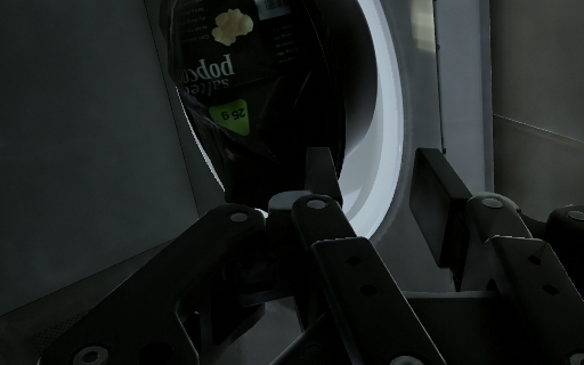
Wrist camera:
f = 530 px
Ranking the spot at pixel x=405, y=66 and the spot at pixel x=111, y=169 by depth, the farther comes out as the spot at pixel x=111, y=169.
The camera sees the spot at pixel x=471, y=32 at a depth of 27 cm.
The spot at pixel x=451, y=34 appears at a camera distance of 26 cm.
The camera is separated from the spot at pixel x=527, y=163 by 30 cm.
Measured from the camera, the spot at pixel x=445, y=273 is 30 cm away.
